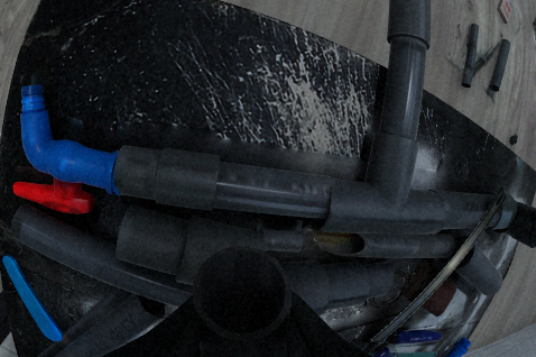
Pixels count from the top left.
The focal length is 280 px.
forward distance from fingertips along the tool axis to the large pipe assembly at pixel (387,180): 9 cm
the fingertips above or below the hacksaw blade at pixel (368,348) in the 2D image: above
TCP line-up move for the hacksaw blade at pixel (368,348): 11 cm right, 15 cm down
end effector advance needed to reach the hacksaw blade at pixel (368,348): 9 cm
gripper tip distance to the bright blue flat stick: 22 cm
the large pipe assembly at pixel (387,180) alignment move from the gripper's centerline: 9 cm right, 2 cm up
